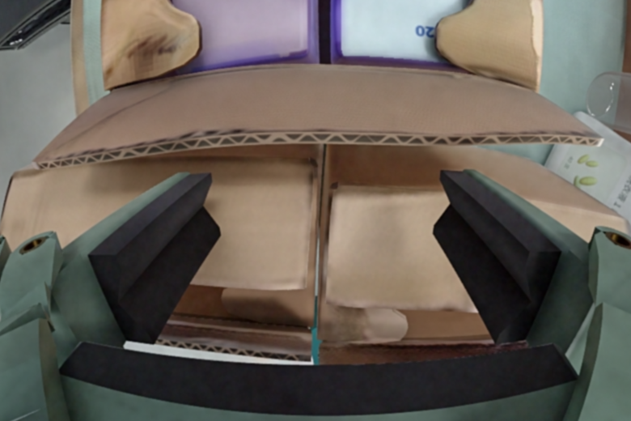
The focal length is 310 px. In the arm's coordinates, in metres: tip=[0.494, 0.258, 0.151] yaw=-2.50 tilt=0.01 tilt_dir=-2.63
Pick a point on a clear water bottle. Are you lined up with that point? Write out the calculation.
Clear water bottle: pixel (628, 100)
Where the gripper would land: (328, 127)
Gap right in the image ≈ 0.272 m
Gap up in the image ≈ 0.067 m
Image right, in the arm's axes = (cos(yaw), sin(yaw)) = (cos(-2.50), sin(-2.50)) = (-0.801, -0.598)
Image up, in the arm's axes = (-sin(yaw), cos(yaw)) = (0.598, -0.801)
Move = gap right * image right + gap up * image up = 0.272 * (-0.801, -0.598) + 0.067 * (0.598, -0.801) = (-0.178, -0.216) m
Target = tip + move = (0.494, 0.258) + (-0.178, -0.216) = (0.316, 0.042) m
Length of the move = sqrt((-0.178)^2 + (-0.216)^2) = 0.280 m
Lined up (within 0.02 m)? 0.280 >= 0.02, so no
